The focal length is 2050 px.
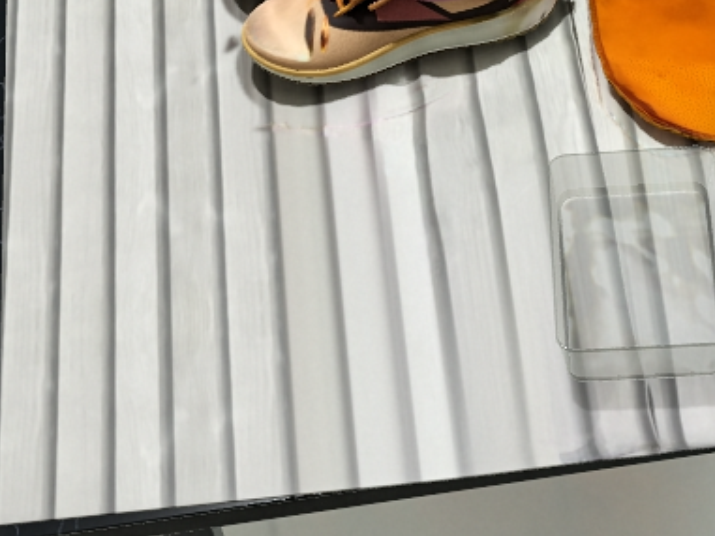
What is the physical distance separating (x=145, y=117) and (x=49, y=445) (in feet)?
1.02

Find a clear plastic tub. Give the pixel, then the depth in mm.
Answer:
[625, 210], 1510 mm

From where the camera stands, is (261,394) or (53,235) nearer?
(261,394)

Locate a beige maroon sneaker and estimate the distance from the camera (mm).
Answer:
(321, 21), 1602 mm

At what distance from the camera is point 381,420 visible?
1425mm

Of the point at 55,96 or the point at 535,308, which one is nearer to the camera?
the point at 535,308

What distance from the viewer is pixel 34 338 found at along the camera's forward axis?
4.944 ft

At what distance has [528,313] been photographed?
57.71 inches

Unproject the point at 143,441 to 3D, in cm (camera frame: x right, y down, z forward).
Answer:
(-15.0, 12.2, 143.8)

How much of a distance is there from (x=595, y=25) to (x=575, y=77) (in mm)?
54

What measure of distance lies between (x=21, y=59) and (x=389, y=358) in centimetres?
44.8

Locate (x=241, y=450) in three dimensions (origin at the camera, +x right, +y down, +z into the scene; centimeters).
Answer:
(-8.1, 12.7, 142.4)

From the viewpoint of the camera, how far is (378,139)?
1.59 metres

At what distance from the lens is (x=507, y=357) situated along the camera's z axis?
144.5 cm

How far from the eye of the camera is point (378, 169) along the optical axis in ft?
5.14

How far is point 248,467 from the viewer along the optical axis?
4.640 feet

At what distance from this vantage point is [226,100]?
1.63 meters

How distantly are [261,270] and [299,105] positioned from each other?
16.5 cm

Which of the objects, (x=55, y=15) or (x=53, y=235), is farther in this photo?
(x=55, y=15)
